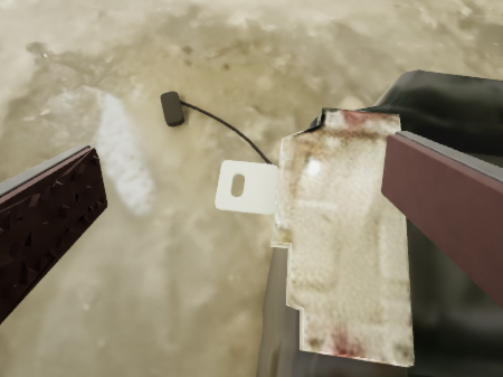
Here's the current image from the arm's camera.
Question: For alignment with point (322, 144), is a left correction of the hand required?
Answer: No.

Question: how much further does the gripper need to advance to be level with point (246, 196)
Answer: 5.0 centimeters.

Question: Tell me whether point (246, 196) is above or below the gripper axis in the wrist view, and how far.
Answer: Down 3.1 centimeters.

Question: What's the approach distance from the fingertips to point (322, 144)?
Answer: 5.6 centimeters.

